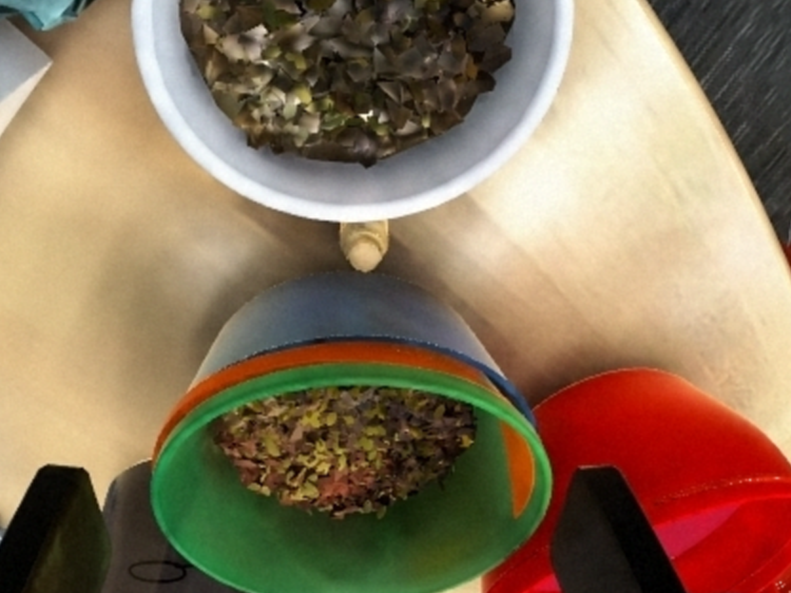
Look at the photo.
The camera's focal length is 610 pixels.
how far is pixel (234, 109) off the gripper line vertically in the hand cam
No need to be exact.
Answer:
Up: 5 centimetres.
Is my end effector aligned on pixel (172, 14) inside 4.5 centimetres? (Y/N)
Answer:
N.
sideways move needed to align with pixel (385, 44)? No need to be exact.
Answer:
Right: 1 centimetre.
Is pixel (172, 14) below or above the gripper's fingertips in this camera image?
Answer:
In the camera image, pixel (172, 14) is above the gripper's fingertips.
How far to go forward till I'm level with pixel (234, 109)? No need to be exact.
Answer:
6 centimetres.
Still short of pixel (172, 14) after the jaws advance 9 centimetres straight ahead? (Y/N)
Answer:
N.
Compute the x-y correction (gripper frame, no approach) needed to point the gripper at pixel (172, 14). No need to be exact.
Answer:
Move 3 centimetres left and 7 centimetres up.
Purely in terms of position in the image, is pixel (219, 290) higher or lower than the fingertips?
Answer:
Pixel (219, 290) is higher in the image.
